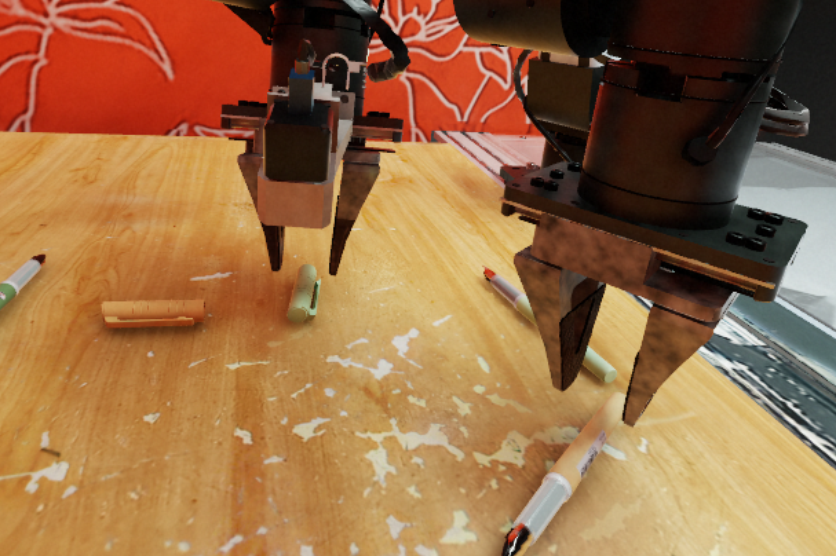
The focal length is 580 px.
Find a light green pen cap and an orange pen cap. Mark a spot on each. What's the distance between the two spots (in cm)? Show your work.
Light green pen cap: at (303, 308), depth ≈ 34.8 cm
Orange pen cap: at (179, 310), depth ≈ 33.7 cm
Gap in the image plane ≈ 7.0 cm
Depth gap = 34.8 - 33.7 = 1.1 cm
Distance = sqrt(gap in the image plane^2 + depth gap^2) = sqrt(7.0^2 + 1.1^2) = 7.1 cm
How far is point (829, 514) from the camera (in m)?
0.247
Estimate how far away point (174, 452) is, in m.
0.251
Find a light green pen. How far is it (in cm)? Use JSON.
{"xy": [499, 285], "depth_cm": 40.1}
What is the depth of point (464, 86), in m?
0.872
